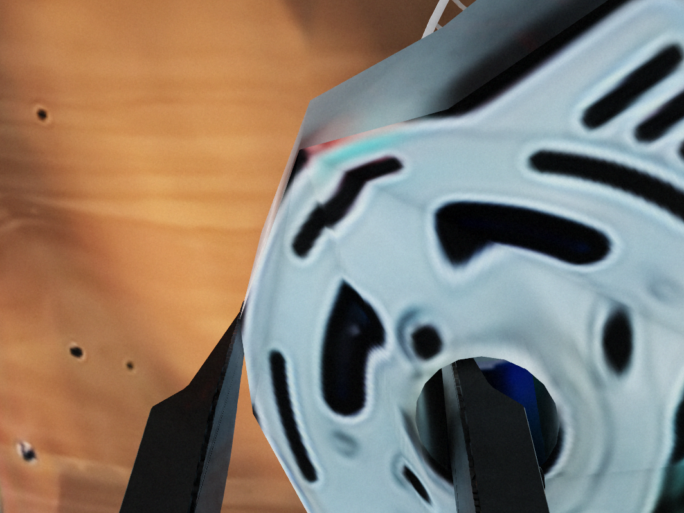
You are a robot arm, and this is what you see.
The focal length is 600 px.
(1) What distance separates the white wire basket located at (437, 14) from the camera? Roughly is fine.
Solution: 20 centimetres
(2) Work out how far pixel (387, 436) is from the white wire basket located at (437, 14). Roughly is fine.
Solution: 14 centimetres
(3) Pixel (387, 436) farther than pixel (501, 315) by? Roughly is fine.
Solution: 2 centimetres
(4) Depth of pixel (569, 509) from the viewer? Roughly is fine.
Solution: 12 centimetres
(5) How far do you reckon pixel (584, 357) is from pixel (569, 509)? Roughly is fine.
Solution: 3 centimetres
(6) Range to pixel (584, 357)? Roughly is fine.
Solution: 11 centimetres
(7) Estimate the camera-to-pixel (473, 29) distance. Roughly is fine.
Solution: 11 centimetres
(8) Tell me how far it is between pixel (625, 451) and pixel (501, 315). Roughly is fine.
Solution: 4 centimetres
